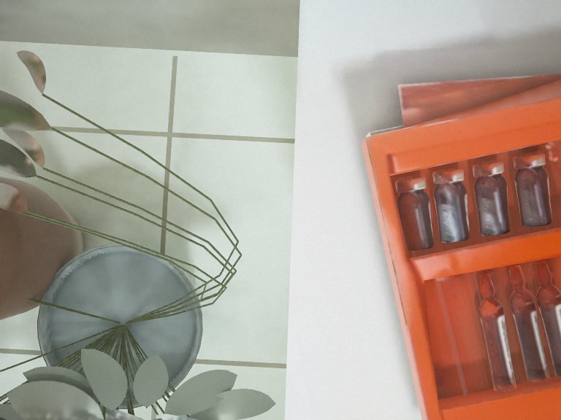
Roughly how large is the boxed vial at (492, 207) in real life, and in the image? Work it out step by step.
Real span ≈ 5.0 cm
Edge pixels: (487, 163), (496, 234)
Span in the image = √((496 - 487)² + (234 - 163)²) = 72 px
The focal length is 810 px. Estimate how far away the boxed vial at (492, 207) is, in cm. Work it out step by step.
Depth = focal length × real span / span in the image = 810 × 5.0 / 72 = 56.2 cm
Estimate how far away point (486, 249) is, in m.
0.55
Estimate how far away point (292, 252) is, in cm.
61.7
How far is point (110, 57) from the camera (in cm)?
148.8
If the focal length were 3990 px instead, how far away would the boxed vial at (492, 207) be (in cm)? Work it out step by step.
Depth = focal length × real span / span in the image = 3990 × 5.0 / 72 = 277.1 cm
